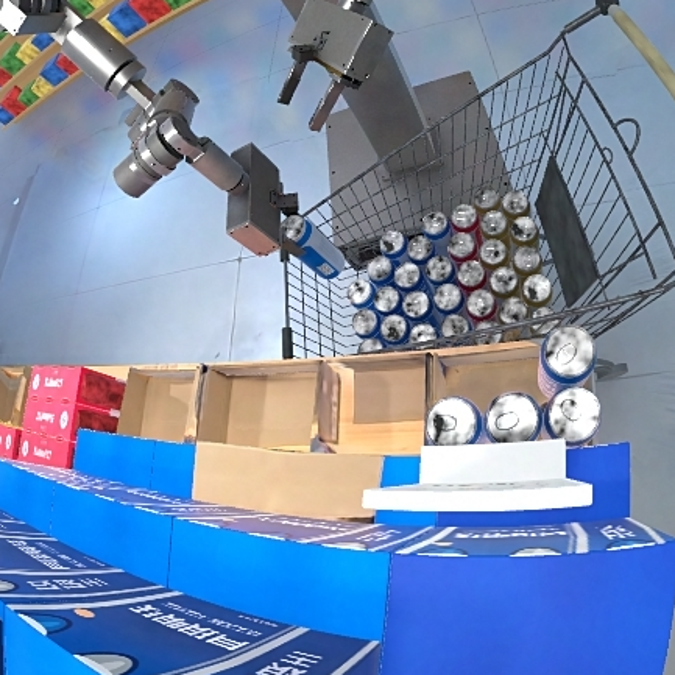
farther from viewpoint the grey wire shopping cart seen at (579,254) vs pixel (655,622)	the grey wire shopping cart seen at (579,254)
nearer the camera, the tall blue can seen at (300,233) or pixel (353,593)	pixel (353,593)
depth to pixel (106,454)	65 centimetres
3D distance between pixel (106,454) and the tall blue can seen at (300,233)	49 centimetres
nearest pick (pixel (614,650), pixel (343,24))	pixel (614,650)
